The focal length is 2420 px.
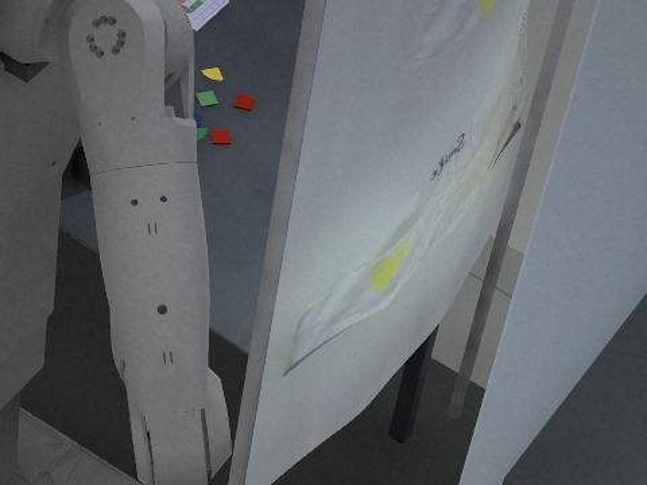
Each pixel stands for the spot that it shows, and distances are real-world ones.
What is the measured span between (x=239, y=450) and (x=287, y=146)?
56.6cm

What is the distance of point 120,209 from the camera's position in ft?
8.267

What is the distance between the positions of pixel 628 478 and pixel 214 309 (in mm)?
568

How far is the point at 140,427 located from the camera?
100.55 inches

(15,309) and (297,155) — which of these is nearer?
(297,155)

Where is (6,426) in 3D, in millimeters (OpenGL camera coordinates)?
(-430, -249, -3285)

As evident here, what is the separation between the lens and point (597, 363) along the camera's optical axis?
3126 mm

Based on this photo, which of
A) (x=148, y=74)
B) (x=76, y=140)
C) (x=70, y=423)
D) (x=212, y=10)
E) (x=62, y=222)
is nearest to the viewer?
(x=148, y=74)

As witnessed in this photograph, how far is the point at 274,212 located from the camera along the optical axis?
270.0cm

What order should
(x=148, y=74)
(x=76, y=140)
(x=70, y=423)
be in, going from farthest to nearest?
(x=70, y=423), (x=76, y=140), (x=148, y=74)

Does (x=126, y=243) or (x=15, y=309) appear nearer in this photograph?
(x=126, y=243)

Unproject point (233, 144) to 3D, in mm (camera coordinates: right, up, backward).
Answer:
(-122, 133, -3296)

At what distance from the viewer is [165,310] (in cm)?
260.0

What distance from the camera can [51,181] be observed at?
9.570 feet

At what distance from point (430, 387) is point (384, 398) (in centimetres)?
8.2

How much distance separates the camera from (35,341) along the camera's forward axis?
3.162 metres

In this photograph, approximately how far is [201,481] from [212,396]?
0.299ft

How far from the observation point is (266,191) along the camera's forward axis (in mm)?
3248

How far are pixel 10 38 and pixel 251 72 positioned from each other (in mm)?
862

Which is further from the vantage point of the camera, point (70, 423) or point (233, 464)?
point (70, 423)

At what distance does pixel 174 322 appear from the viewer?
8.266 feet

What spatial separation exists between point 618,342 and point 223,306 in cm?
51.7

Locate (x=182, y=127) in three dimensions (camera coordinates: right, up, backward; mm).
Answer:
(-148, 121, -2537)
